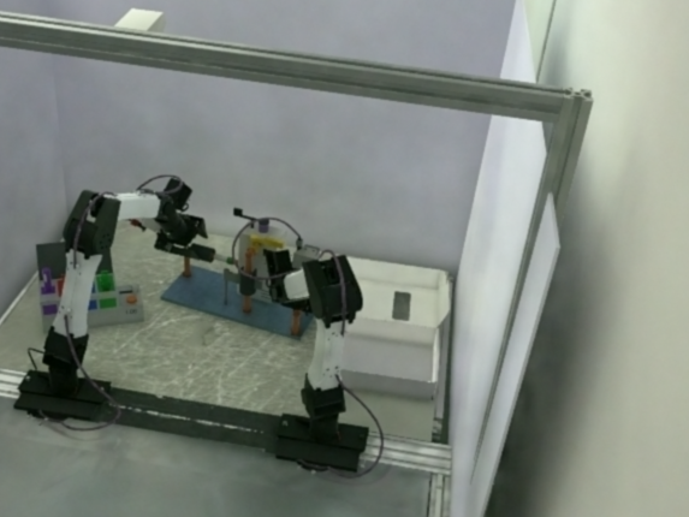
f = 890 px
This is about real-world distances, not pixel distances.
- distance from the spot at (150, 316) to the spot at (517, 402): 98cm.
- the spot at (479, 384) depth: 173cm.
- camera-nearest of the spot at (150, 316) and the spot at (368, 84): The spot at (368, 84).
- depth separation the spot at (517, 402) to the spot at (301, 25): 38cm.
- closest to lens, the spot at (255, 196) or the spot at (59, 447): The spot at (59, 447).
